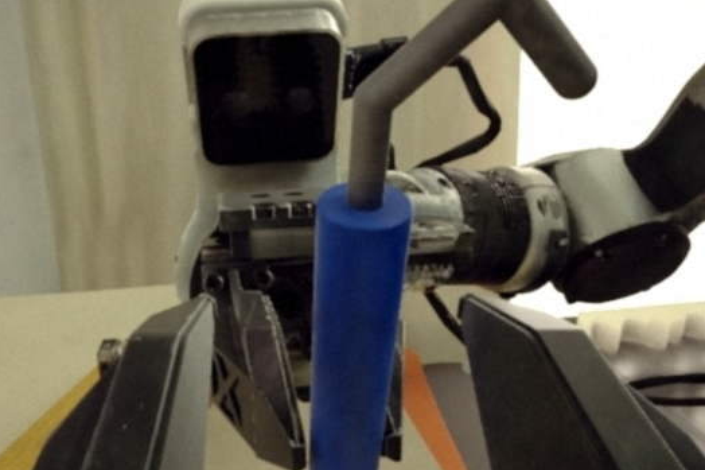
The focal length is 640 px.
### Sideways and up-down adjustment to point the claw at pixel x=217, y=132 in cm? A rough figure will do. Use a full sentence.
Lining up the fingers on pixel x=217, y=132 means moving them 3 centimetres to the left and 0 centimetres up.

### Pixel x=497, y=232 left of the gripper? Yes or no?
No

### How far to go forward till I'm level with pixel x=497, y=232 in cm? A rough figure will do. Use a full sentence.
The along-axis distance from the fingertips to pixel x=497, y=232 works out to 17 centimetres.

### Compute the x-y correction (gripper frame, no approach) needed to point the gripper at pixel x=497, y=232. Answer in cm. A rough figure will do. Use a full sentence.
The in-plane displacement from the gripper axis to pixel x=497, y=232 amounts to 9 centimetres to the right and 7 centimetres down.

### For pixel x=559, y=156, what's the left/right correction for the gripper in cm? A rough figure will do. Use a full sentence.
In the left-right direction, pixel x=559, y=156 is displaced from the claw by 13 centimetres to the right.

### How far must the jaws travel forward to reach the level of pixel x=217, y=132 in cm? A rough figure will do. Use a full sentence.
Pixel x=217, y=132 lies ahead of the gripper tips, along the gripper axis, by 9 centimetres.

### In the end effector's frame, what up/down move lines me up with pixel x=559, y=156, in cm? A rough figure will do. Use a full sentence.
The TCP, moving up or down in the tool frame to center on pixel x=559, y=156, needs to go 5 centimetres down.

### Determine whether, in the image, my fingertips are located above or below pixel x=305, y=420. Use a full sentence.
The fingertips appear above pixel x=305, y=420 in the image.

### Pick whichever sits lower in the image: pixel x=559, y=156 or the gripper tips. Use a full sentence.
The gripper tips are lower in the image.

